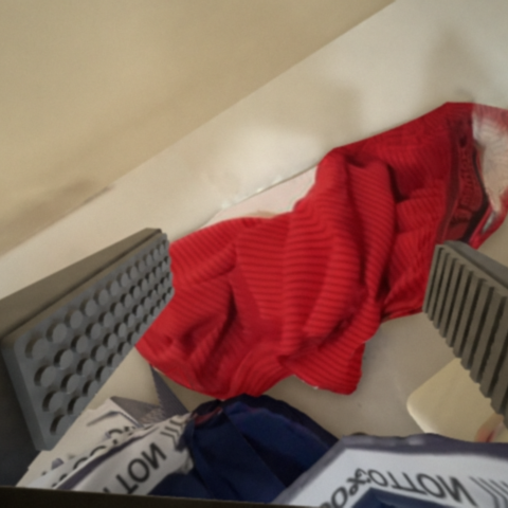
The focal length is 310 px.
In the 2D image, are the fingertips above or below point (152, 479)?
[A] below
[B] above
B
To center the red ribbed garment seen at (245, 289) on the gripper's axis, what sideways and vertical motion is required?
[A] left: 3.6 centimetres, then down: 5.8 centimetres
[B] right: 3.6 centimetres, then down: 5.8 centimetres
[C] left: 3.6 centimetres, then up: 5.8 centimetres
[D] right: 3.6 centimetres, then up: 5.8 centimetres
A
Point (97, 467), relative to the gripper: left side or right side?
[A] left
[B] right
A
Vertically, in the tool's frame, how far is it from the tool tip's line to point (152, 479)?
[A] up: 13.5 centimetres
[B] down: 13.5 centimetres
B
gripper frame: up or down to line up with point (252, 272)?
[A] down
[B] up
A
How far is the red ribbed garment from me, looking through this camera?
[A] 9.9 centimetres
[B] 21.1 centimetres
B
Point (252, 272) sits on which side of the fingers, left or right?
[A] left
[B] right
A
